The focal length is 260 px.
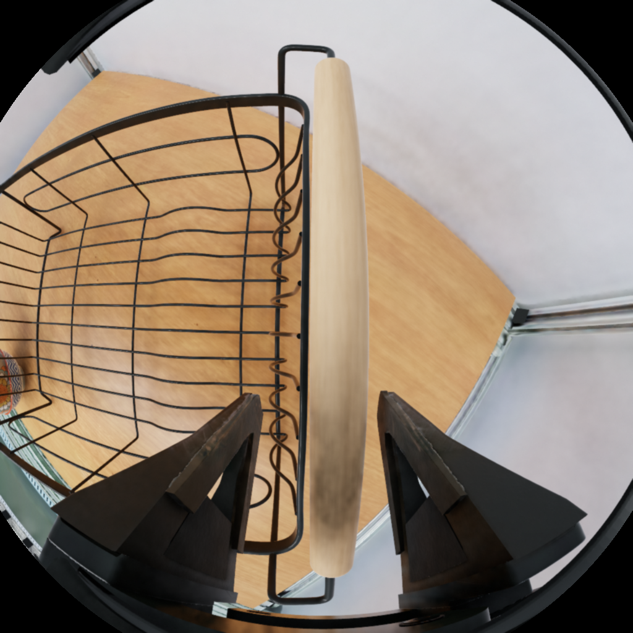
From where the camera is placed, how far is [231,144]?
0.933 feet

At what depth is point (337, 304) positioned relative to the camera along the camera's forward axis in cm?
7.4

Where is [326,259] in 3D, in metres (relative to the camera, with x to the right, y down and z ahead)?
(0.003, -0.017, 0.076)

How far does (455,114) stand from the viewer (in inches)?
6.21

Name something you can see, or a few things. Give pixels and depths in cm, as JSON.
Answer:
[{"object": "black wire dish rack", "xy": [344, 242], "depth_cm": 7.5}]

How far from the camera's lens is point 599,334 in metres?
0.173

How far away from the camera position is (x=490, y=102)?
12.3 centimetres

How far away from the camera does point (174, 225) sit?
27.1 centimetres

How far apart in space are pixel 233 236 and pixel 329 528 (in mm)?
285

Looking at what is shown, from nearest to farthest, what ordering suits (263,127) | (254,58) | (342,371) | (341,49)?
(342,371) → (341,49) → (254,58) → (263,127)

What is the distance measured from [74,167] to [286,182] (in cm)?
42.8

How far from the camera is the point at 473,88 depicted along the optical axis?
0.399 feet

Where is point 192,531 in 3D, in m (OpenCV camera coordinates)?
(-0.028, 0.048, 0.038)

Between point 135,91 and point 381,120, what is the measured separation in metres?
0.509

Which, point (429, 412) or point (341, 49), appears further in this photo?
point (429, 412)

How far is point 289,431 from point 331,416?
0.221 metres

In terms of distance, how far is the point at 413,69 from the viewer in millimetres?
139

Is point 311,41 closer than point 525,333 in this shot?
Yes
